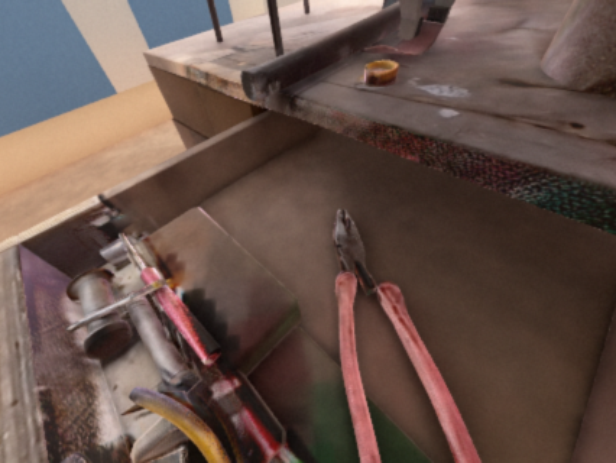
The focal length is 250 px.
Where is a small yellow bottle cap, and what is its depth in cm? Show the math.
Position in the image: (379, 74)
Opposite edges: (364, 73), (397, 73)
Size in the image = 397 − 364 = 33 px
Actual size ≈ 3.0 cm
Depth = focal length × actual size ÷ size in the image = 250 × 3.0 ÷ 33 = 22.7 cm
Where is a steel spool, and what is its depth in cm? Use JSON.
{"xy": [99, 288], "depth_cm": 21.6}
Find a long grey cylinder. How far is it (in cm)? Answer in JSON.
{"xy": [373, 29], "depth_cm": 31.4}
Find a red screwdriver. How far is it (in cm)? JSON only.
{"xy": [211, 349], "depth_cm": 15.5}
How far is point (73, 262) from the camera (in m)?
0.254
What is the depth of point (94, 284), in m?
0.218
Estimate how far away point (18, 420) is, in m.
0.124
